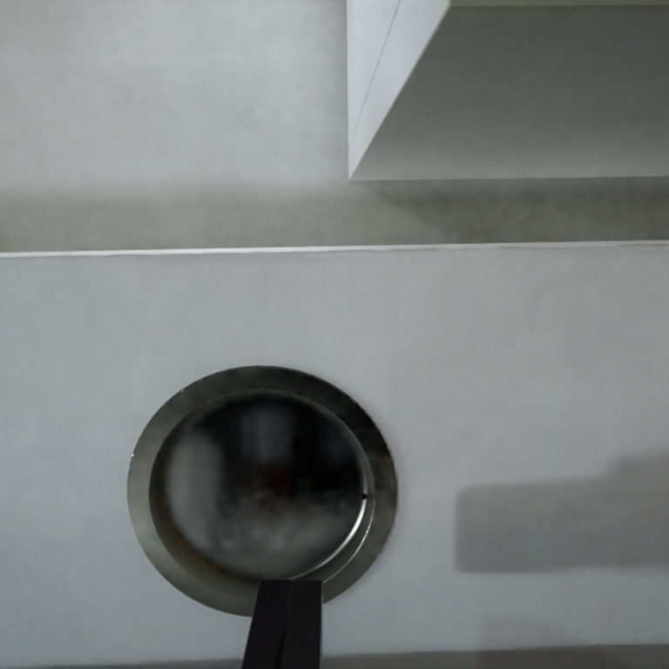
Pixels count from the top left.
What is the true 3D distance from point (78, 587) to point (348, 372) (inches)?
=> 3.2
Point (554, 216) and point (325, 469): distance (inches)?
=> 28.0
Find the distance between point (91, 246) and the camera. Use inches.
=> 29.9
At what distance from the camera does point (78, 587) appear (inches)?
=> 5.6
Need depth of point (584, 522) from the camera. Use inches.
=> 5.6
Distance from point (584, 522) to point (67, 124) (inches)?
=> 30.4
